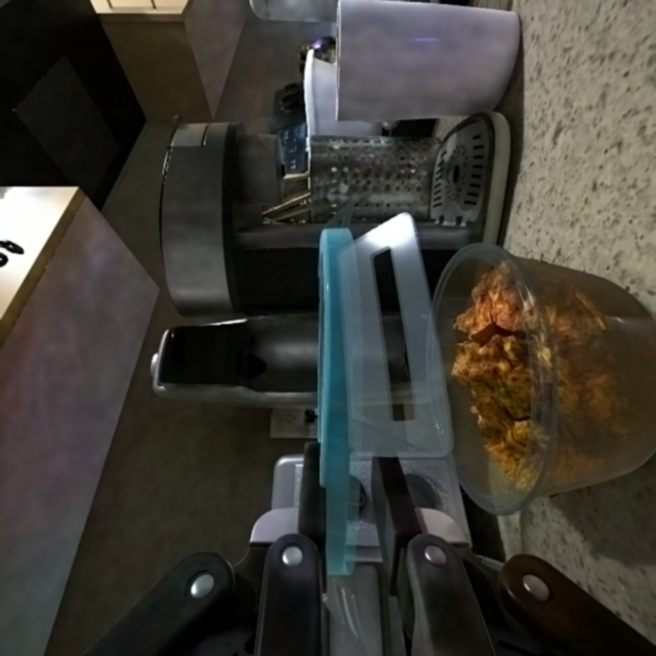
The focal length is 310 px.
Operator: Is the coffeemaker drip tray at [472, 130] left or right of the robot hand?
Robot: Right.
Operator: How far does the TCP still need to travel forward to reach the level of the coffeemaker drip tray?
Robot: Around 9.7 in.
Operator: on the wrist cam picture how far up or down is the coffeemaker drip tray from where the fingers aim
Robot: Up: 7.0 in.
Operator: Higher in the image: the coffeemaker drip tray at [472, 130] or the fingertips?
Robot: The coffeemaker drip tray at [472, 130].
